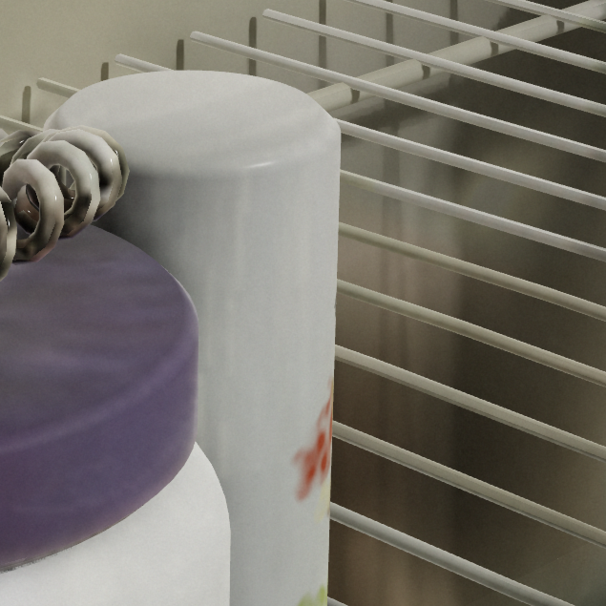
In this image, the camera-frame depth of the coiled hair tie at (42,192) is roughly 42.7 cm.
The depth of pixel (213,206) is 48.1 cm.
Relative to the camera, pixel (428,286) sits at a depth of 95.2 cm.
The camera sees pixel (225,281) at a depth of 48.5 cm.
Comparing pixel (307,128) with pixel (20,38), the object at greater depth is pixel (20,38).
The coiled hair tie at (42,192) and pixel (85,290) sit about 2.7 cm from each other.
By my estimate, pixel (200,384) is 49.0 cm from the camera.
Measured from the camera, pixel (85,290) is 45.0 cm away.
